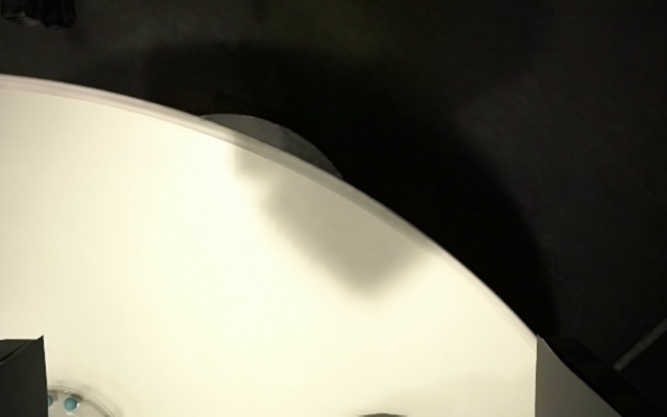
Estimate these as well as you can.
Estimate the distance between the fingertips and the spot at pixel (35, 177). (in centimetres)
28.4 cm.
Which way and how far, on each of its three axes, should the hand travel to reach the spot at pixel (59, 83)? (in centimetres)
Left by 13.7 cm, up by 7.2 cm, forward by 22.8 cm.
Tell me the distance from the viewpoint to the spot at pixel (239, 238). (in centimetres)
36.9 cm.
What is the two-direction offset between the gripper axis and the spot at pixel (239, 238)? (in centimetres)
Left by 4.6 cm, down by 1.3 cm.
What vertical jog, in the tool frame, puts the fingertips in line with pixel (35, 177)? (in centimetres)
Up by 2.2 cm.
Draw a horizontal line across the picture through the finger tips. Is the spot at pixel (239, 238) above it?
Yes.
